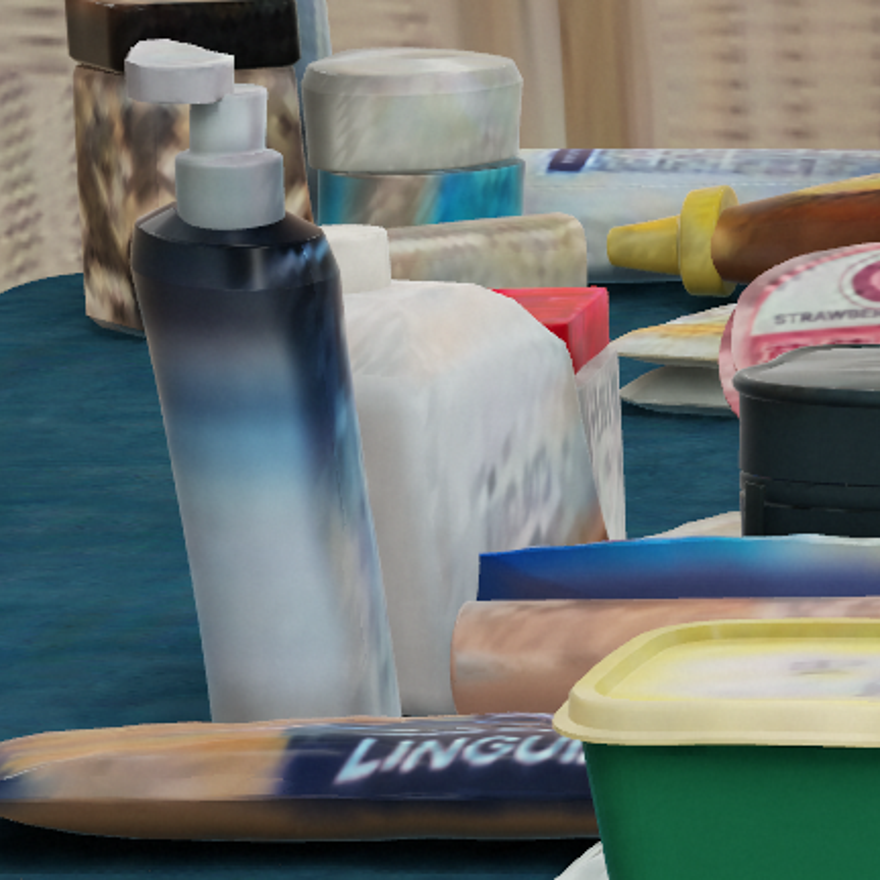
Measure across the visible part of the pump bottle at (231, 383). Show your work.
True size ~ 4.0 cm
Endpoints: (159, 394), (350, 367)
Size in pixels = sqrt((350 - 159)**2 + (394 - 367)**2) = 193 px
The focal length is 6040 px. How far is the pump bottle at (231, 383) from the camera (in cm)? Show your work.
Distance = focal length * true size / size in pixels = 6040 * 4.0 / 193 = 125.2 cm
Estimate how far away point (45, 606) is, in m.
1.450
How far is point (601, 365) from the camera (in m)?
1.403
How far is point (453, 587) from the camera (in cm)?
129.7
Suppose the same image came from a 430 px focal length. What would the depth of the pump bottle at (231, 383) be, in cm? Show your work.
Distance = focal length * true size / size in pixels = 430 * 4.0 / 193 = 8.9 cm
